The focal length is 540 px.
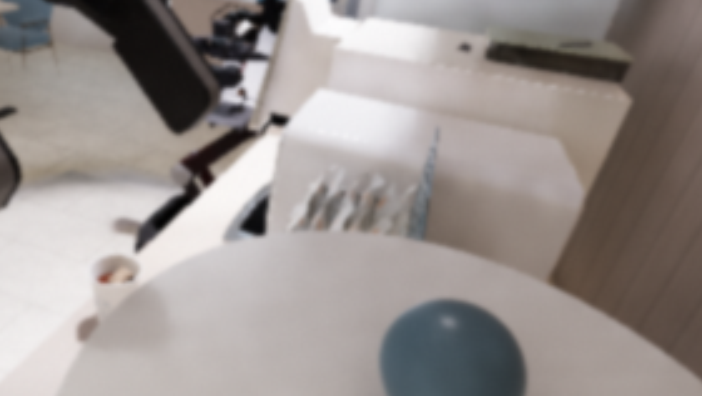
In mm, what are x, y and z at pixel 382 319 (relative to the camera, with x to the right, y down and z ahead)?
(7, 39, 173)

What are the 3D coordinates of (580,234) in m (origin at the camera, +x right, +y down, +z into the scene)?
(0.348, 0.064, 0.977)

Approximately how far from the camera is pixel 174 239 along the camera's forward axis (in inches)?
37.16

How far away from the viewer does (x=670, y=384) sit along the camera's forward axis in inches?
6.95

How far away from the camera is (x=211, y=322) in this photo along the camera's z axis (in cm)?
15.3

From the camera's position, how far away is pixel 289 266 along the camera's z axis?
0.613 ft

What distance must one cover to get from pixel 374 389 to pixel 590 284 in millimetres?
788

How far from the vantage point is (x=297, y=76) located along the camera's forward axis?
820mm

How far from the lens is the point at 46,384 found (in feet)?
1.97

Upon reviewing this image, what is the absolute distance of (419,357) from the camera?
11.8cm

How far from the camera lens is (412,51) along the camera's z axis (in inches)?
29.84

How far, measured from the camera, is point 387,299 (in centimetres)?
18.3

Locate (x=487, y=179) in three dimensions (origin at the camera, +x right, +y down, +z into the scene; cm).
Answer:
(11.7, -1.5, 54.9)
